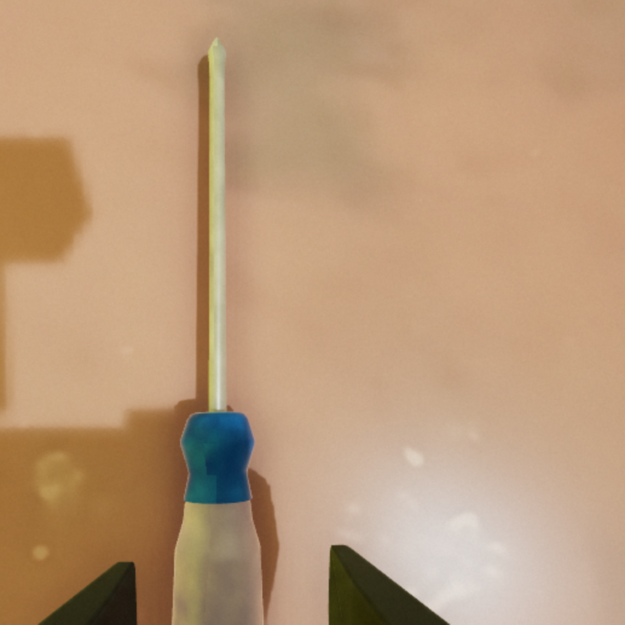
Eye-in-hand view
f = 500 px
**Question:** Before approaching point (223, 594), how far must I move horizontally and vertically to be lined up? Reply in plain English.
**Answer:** The alignment correction needed for point (223, 594) in the end effector's frame is 0.1 in left and 0.2 in down.

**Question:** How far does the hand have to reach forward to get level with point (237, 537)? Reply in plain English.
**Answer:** Ignoring sideways offset, point (237, 537) is ahead of the fingertips along the tool axis by 0.4 in.

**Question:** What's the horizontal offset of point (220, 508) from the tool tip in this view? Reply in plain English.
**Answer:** Centering the tool tip on point (220, 508) calls for a sideways translation of 0.1 in left.

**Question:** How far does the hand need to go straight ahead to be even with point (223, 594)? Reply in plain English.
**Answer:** The approach depth from the fingertips to point (223, 594) is about 0.2 in.

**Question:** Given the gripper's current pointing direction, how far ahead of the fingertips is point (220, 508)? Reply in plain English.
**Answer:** Along the tool axis, point (220, 508) sits beyond the tool tip by 0.5 in.

